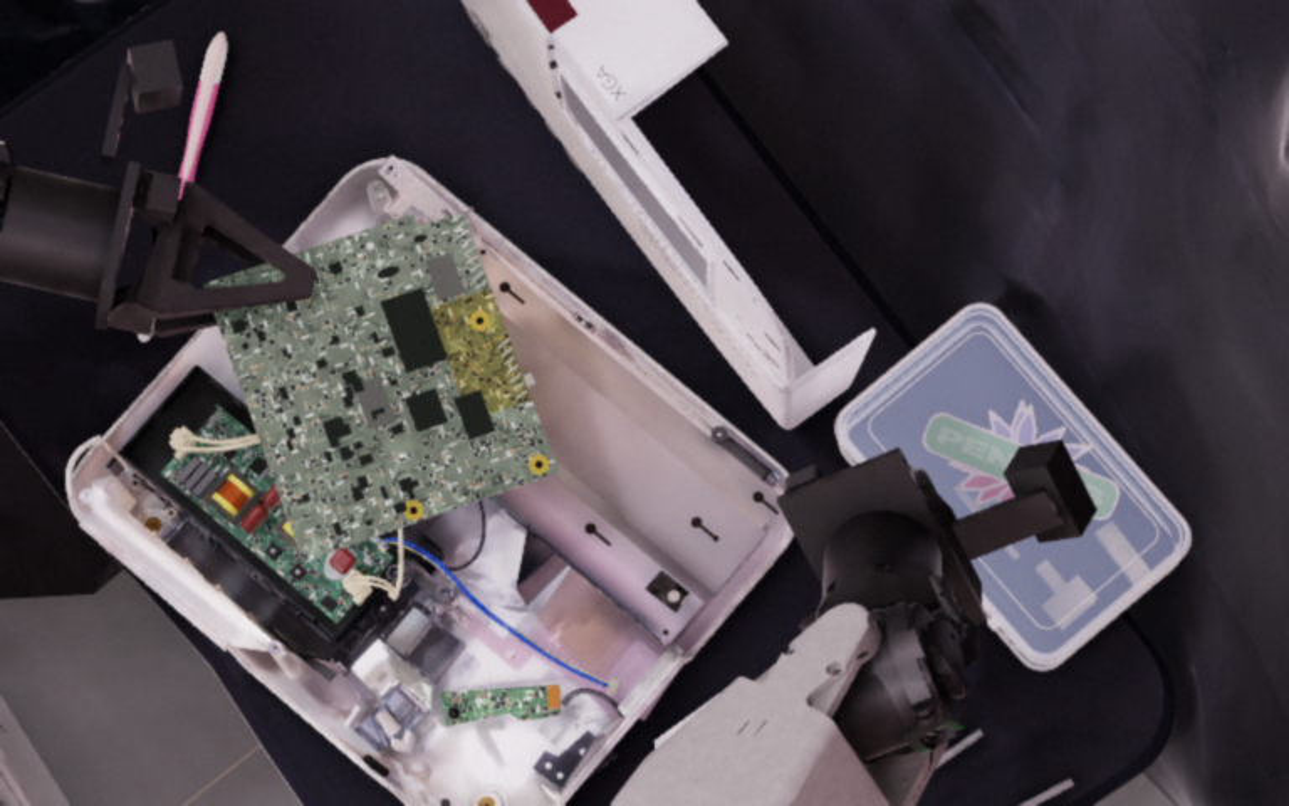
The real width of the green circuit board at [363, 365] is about fourteen centimetres.
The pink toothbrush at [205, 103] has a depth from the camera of two hundred thirty-five centimetres.
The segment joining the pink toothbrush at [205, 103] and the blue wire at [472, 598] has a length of thirty-one centimetres.
